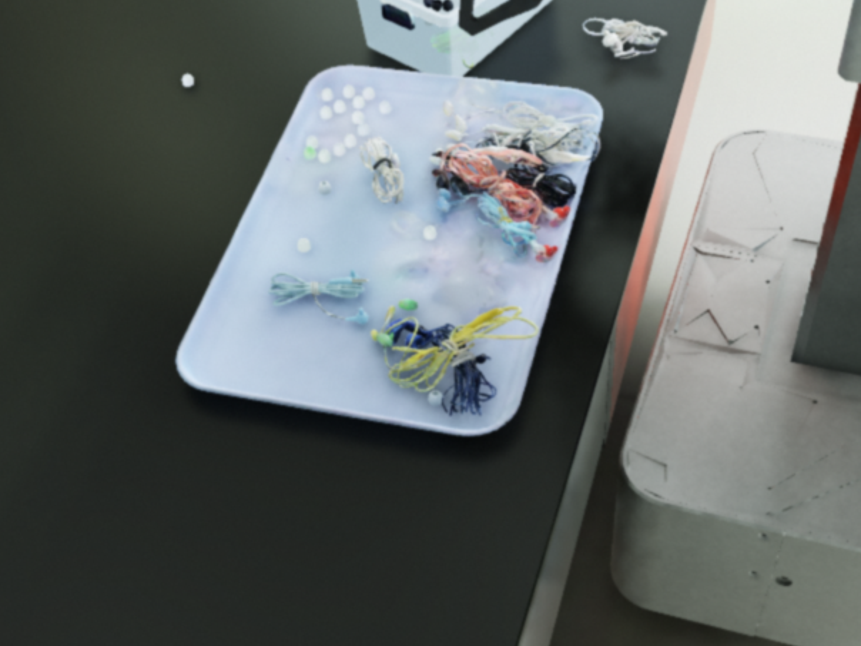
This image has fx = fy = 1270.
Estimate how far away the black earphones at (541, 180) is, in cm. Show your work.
Physical size ≈ 5.9 cm
Opposite edges: (514, 161), (571, 202)
Size in the image = √((571 − 514)² + (202 − 161)²) = 70 px
Depth = focal length × physical size ÷ size in the image = 1270 × 5.9 ÷ 70 = 107.0 cm
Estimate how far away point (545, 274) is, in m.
0.98
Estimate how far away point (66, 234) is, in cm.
106.2
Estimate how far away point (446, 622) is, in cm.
82.1
